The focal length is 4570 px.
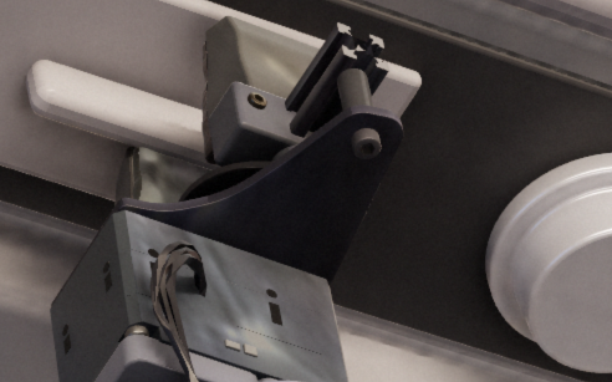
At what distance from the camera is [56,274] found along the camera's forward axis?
92.0 cm

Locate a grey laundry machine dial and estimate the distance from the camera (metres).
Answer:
(605, 283), 0.930 metres

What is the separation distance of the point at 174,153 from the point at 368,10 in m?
0.048

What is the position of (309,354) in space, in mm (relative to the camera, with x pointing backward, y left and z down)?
(-817, -1, 29)

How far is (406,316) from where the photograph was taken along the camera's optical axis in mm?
952

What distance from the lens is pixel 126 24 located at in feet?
2.908

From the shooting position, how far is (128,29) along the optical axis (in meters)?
0.887

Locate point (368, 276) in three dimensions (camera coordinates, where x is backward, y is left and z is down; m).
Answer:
(-0.943, -0.013, 0.018)

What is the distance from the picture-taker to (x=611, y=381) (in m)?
0.973

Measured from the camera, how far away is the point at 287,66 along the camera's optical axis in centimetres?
86.3

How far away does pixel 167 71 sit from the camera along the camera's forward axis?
895 millimetres

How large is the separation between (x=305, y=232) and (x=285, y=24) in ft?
0.255

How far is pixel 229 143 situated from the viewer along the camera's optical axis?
32.93 inches
